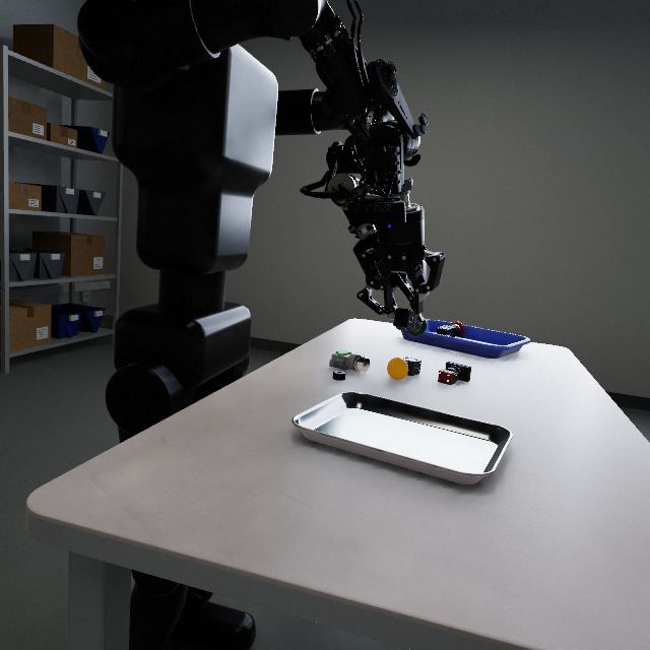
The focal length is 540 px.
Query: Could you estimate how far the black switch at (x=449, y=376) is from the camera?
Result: 93.2 centimeters.
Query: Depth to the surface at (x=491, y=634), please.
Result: 34.1 centimeters.
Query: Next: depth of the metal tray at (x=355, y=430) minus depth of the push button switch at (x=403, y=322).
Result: -22.6 centimeters.
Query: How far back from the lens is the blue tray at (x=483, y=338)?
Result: 138.0 centimeters.
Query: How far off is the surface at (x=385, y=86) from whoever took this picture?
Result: 72.0 centimeters.
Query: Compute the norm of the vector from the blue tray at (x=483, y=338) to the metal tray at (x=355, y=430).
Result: 80.3 centimeters.
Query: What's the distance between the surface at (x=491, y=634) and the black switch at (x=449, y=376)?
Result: 61.1 centimeters.
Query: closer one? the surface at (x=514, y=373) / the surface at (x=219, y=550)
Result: The surface at (x=219, y=550).
